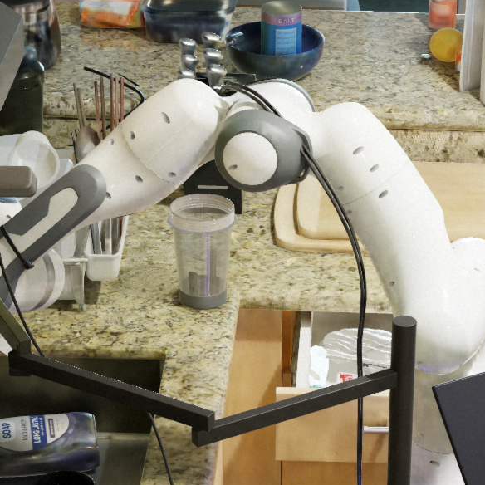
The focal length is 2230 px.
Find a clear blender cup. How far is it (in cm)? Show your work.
Location: (201, 217)
Endpoints: (190, 308), (205, 193)
Apparent size = √((205 - 190)² + (308 - 193)²) = 116 px
Actual size ≈ 17.8 cm
Depth = focal length · actual size / apparent size = 2230 · 17.8 / 116 = 342.2 cm
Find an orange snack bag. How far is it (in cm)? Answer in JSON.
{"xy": [100, 17], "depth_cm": 415.5}
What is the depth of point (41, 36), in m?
3.95
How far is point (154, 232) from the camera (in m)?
3.67
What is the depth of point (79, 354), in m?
3.32
